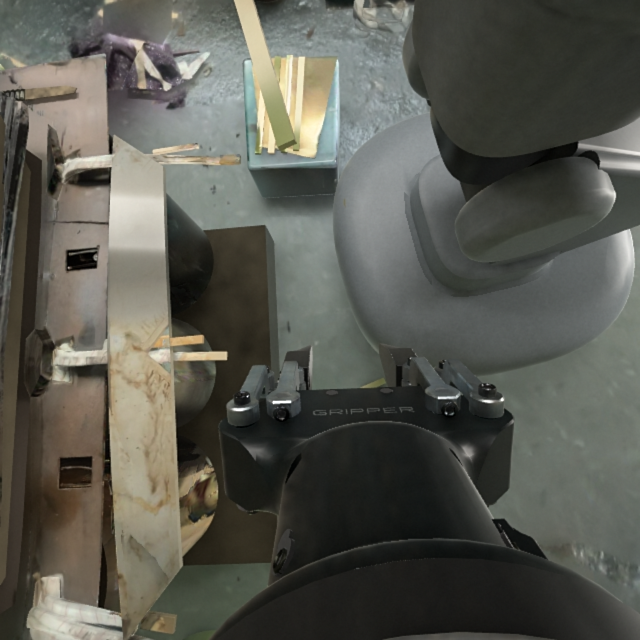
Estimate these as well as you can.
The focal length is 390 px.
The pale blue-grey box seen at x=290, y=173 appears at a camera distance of 0.919 metres.
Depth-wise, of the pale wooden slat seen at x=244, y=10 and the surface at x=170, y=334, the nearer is the pale wooden slat seen at x=244, y=10.
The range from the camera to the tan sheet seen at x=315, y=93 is 0.911 metres.
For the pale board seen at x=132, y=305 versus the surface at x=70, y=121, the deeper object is the surface at x=70, y=121.
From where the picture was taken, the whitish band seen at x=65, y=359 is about 0.449 metres away.
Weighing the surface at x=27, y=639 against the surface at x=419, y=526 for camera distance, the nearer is the surface at x=419, y=526.
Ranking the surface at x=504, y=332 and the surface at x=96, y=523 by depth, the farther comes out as the surface at x=504, y=332.
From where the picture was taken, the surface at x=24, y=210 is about 0.453 metres away.
